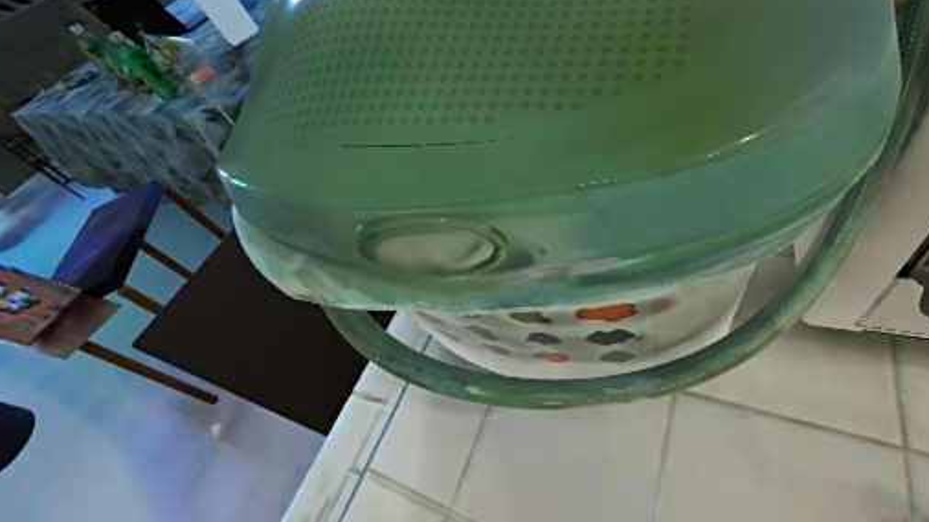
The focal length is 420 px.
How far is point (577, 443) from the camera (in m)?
0.257
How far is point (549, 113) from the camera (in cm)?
10.9
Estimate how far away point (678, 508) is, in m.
0.225
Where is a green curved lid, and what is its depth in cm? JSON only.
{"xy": [463, 65], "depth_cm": 12.5}
